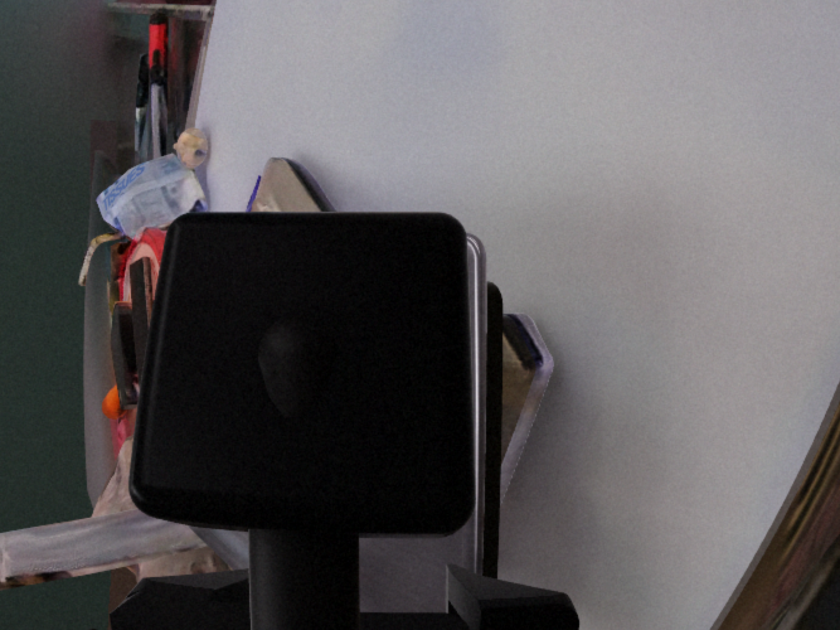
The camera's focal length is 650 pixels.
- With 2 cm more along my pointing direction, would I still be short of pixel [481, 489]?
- yep
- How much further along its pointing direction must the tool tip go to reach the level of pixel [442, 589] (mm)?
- 95 mm
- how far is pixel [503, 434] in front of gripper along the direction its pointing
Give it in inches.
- 6.1 in
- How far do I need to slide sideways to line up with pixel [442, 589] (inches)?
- right: 1.1 in
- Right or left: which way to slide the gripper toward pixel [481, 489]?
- right
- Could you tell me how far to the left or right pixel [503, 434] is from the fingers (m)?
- right: 0.061 m
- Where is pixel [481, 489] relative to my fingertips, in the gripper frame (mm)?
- right: 40 mm, then up: 12 mm, then forward: 54 mm
